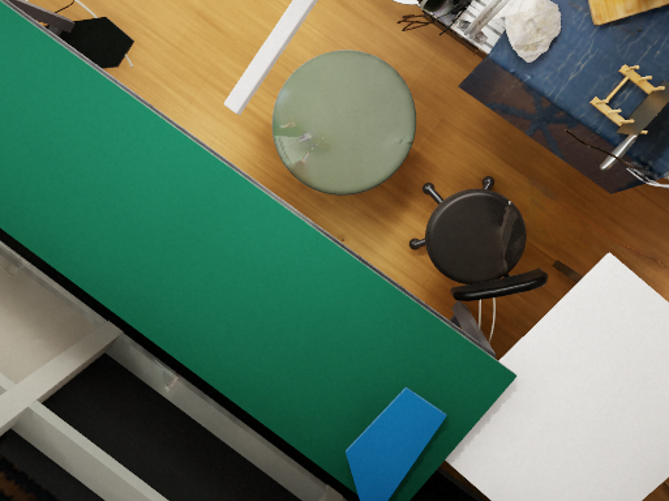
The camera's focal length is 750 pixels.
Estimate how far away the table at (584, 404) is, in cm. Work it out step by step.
Real span ≈ 60.3 cm
Edge pixels: (515, 344), (667, 477)
Span in pixels = √((667 − 515)² + (477 − 344)²) = 202 px
Distance = focal length × real span ÷ span in pixels = 750 × 60.3 ÷ 202 = 223.9 cm
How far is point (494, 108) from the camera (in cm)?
241.9
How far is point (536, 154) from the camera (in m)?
2.858
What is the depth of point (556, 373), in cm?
227.6
